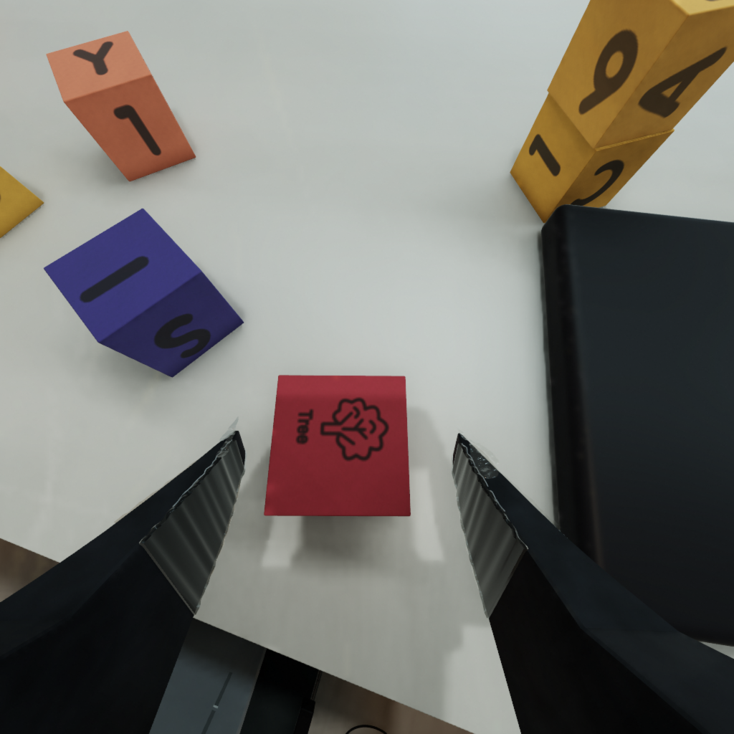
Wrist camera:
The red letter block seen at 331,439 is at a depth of 108 millimetres.
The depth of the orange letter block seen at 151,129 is 194 millimetres.
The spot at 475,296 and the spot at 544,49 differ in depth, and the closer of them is the spot at 475,296.
